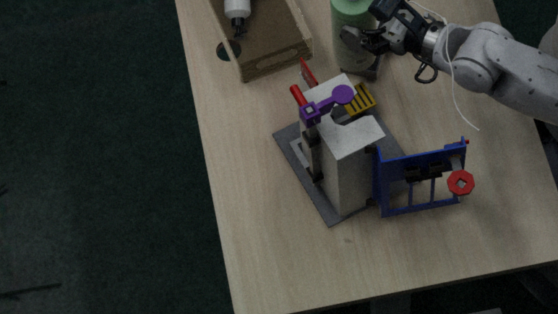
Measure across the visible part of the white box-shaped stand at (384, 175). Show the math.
Actual span ≈ 32.1 cm
Endpoints: (289, 125), (442, 206)
Apparent span = √((442 − 289)² + (206 − 125)²) = 173 px
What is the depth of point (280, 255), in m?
2.39
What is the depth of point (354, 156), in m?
2.24
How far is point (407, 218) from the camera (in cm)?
239.6
